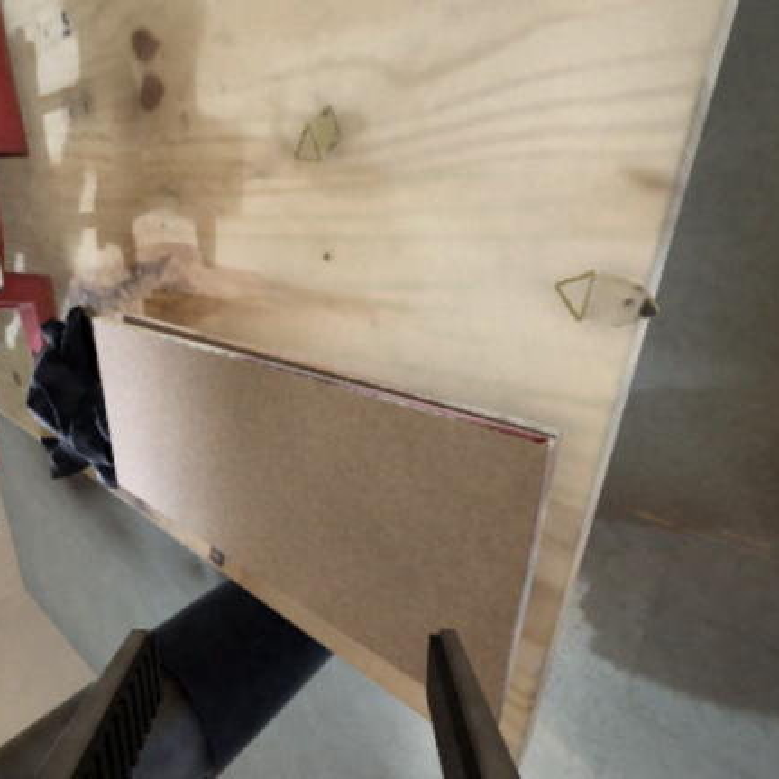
Which would be closer to the fingertips, point (287, 449) or the brass picture hanger at (327, 137)? Answer in a sentence. Point (287, 449), it's closer.
What is the distance between the camera and point (53, 410)? (Unit: millimeters) Tell me briefly. Roughly 400 millimeters.
In order to align with point (53, 410), should the arm translate left or right? Tell me briefly. Easy: left.
Tell me whether the jaws would still fall short of point (363, 453) once pushed 84 millimeters along their axis. no
How far vertically does point (363, 453) sit from the gripper's forward line, in the gripper's own frame? (Unit: millimeters) Tell me briefly. Should be 30 millimeters up.
How much do the fingers need to go left or right to get in line with point (363, 453)? (Unit: millimeters) Tell me briefly. From here, 22 millimeters right.
